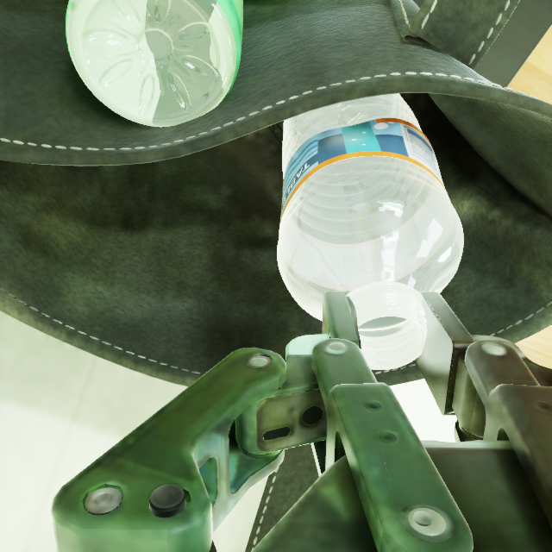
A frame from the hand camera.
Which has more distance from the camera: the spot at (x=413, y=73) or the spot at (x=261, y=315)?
The spot at (x=261, y=315)
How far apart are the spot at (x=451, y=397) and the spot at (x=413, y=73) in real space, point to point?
110 mm
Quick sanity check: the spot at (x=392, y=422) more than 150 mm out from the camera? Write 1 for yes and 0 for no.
0
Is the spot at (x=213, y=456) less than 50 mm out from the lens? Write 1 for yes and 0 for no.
0
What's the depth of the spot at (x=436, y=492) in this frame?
75 mm
